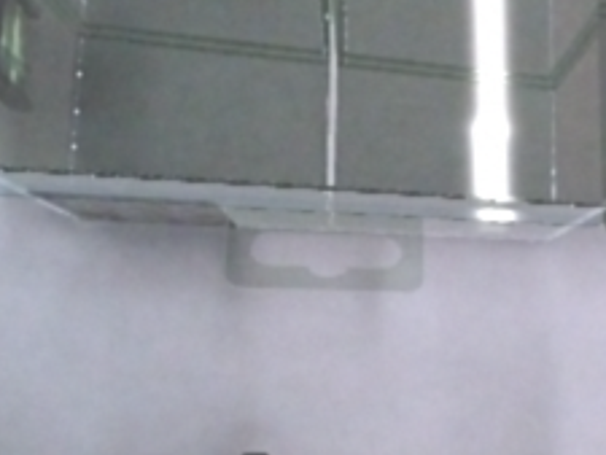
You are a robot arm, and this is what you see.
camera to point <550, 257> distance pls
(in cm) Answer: About 15.9 cm.
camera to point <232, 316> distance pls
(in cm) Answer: About 16.4 cm.
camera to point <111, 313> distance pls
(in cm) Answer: About 16.7 cm.
